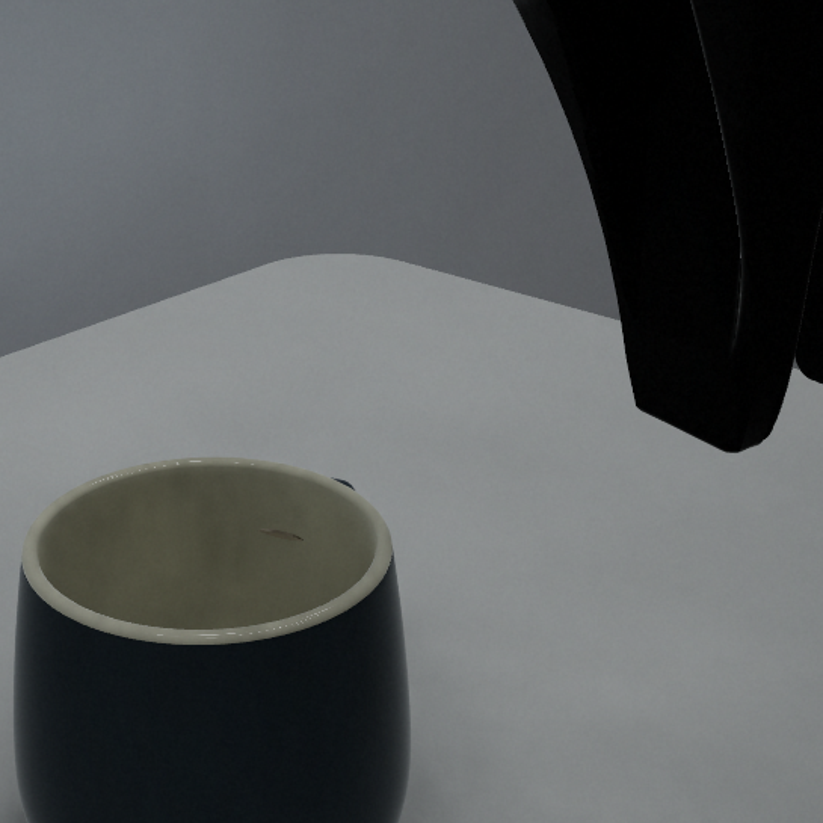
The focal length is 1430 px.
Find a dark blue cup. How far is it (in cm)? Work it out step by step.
Position in the image: (245, 810)
Opposite edges: (13, 701), (409, 701)
Size in the image = 409 - 13 = 396 px
Actual size ≈ 8.6 cm
Depth = focal length * actual size / size in the image = 1430 * 8.6 / 396 = 31.1 cm
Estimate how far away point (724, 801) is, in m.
0.364
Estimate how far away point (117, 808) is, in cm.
29.6
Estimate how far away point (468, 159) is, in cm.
94.4
